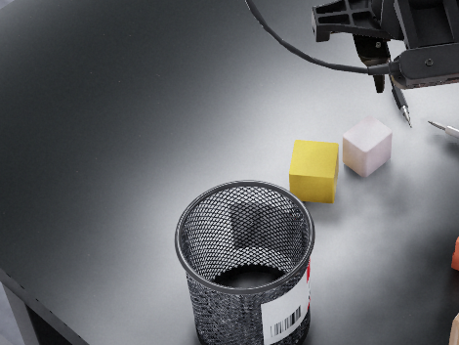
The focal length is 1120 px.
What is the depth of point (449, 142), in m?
0.900
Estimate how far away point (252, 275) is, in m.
0.812
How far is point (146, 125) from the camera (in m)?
0.917
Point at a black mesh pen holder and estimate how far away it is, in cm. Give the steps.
Pixel: (264, 321)
Edges: (189, 290), (310, 258)
Apparent size = sqrt((310 - 189)^2 + (290 - 258)^2) = 125 px
True size ≈ 8.4 cm
Distance = focal length * true size / apparent size = 1120 * 8.4 / 125 = 75.3 cm
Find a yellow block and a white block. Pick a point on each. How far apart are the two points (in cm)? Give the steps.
Yellow block: at (312, 158), depth ≈ 84.9 cm
White block: at (358, 145), depth ≈ 85.8 cm
Offset across the image ≈ 3.7 cm
Depth offset = 85.8 - 84.9 = 0.9 cm
Distance = sqrt(offset across the image^2 + depth offset^2) = sqrt(3.7^2 + 0.9^2) = 3.8 cm
